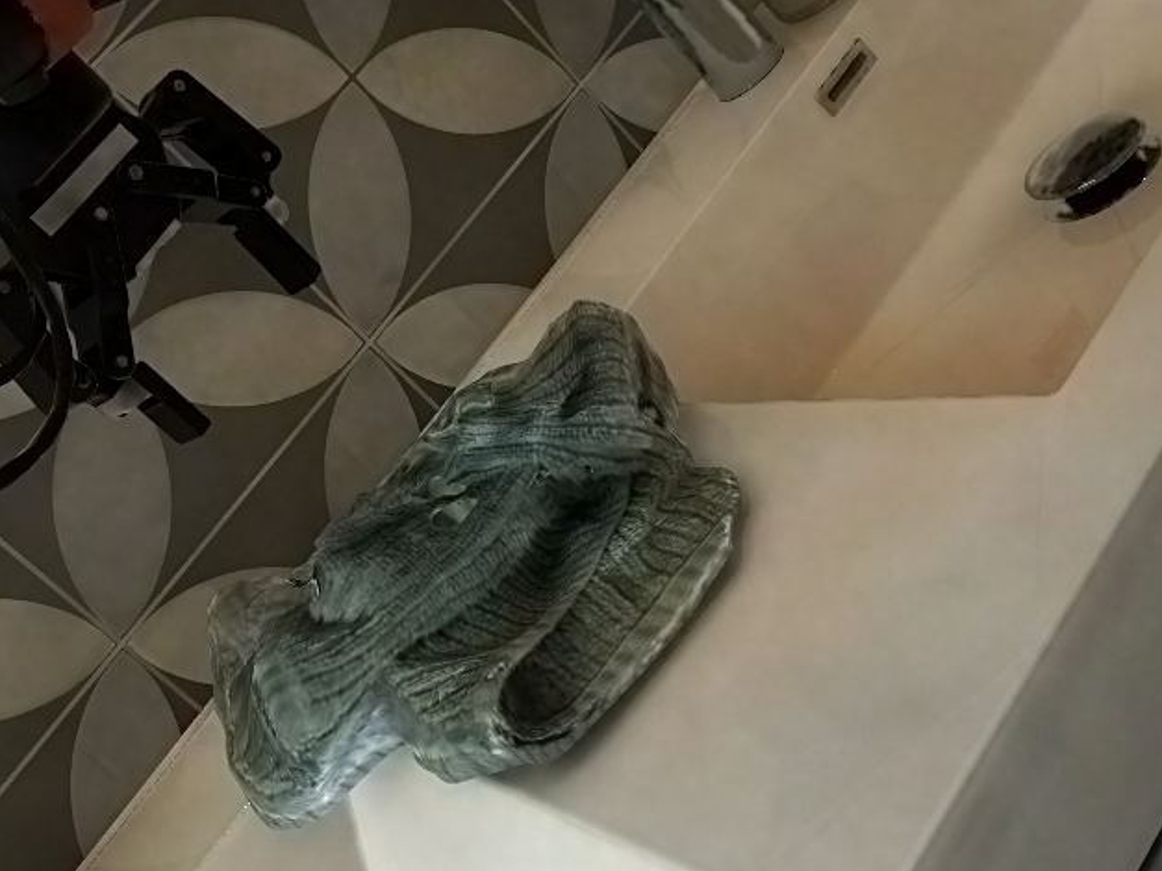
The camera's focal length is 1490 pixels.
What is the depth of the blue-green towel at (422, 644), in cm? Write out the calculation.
Physical size ≈ 24.4 cm
Edge pixels: (244, 793), (677, 433)
Apparent size = √((677 − 244)² + (793 − 433)²) = 563 px
Depth = focal length × physical size / apparent size = 1490 × 24.4 / 563 = 64.6 cm
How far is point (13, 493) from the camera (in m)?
0.80
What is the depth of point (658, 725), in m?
0.52
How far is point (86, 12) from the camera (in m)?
0.49
